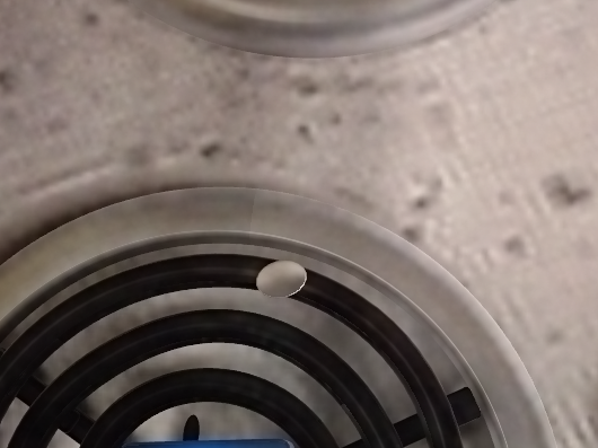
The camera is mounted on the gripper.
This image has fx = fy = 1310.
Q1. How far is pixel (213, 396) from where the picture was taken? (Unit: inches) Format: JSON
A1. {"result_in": 9.8}

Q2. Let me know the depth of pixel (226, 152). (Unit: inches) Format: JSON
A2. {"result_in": 10.8}

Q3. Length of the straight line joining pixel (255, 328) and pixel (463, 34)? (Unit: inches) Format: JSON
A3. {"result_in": 3.1}

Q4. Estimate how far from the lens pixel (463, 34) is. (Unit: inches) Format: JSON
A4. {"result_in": 11.0}

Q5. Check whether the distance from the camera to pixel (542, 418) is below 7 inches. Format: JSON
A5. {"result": false}

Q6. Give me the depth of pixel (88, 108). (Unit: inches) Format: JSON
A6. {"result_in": 10.9}

